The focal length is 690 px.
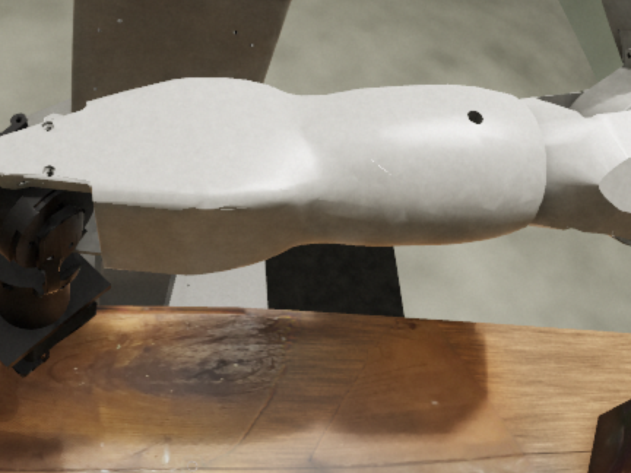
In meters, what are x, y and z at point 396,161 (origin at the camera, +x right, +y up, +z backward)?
(0.046, 0.043, -0.390)

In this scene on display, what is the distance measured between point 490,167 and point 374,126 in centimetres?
7.4

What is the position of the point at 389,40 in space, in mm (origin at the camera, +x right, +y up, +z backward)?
(244, 634, -2162)

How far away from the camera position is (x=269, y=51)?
0.62 meters

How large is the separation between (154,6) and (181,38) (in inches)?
1.75

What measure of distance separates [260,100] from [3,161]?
14.7 cm

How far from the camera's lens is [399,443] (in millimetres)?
614

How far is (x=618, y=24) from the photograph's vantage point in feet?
1.58

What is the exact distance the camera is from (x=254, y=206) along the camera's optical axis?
363 millimetres

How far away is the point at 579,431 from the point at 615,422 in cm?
4.3

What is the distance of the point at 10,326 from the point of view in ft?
1.49

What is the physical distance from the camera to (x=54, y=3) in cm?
184.9

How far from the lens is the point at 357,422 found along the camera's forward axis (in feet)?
2.01

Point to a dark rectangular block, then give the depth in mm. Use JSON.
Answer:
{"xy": [627, 472], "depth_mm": 591}

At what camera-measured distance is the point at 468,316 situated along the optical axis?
167.2cm
